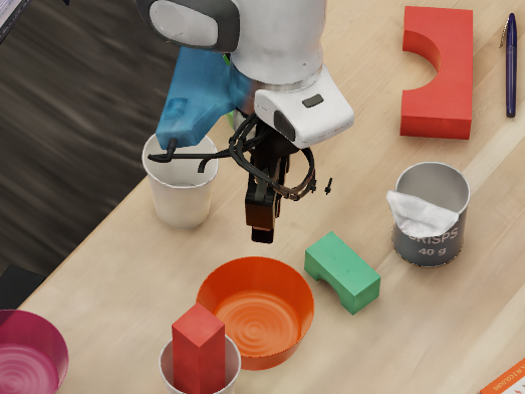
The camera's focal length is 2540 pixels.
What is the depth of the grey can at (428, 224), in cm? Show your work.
Physical size ≈ 11.3 cm
Edge pixels: (428, 160), (428, 268)
Size in the image = 268 − 160 = 108 px
Distance = focal length × physical size / size in the image = 2540 × 11.3 / 108 = 265.8 cm
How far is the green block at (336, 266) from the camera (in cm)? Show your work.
Physical size ≈ 8.4 cm
Edge pixels: (312, 244), (372, 301)
Size in the image = √((372 − 312)² + (301 − 244)²) = 83 px
Distance = focal length × physical size / size in the image = 2540 × 8.4 / 83 = 257.1 cm
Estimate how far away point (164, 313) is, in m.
2.586
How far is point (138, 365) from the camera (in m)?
2.549
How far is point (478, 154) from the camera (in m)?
2.711
